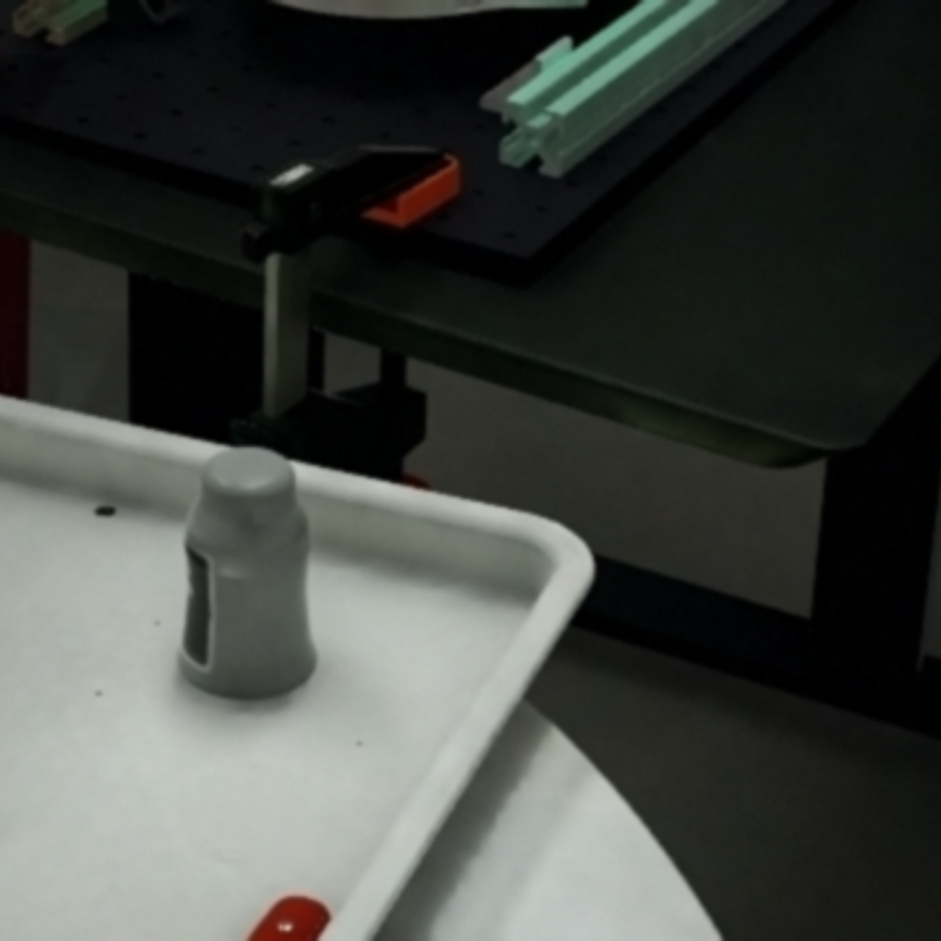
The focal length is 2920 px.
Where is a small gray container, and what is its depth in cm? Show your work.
Pixel: (231, 578)
Edges: (247, 447), (247, 699)
Size in pixels = 699 - 447 = 252 px
Real size ≈ 7.8 cm
Distance from the camera = focal length · real size / size in pixels = 2920 · 7.8 / 252 = 90.4 cm
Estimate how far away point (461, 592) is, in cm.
94.0
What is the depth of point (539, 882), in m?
0.82
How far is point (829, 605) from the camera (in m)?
2.07
